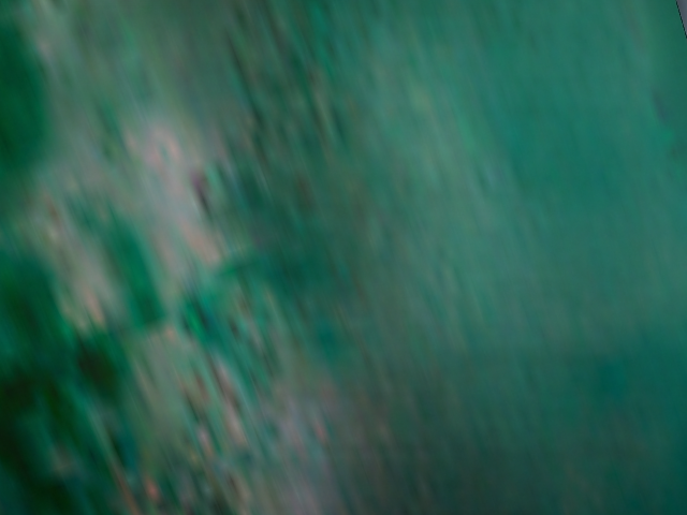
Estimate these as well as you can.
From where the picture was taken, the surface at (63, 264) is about 11.0 centimetres away.
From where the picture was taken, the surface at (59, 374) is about 11.3 centimetres away.
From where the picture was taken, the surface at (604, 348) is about 11.2 centimetres away.
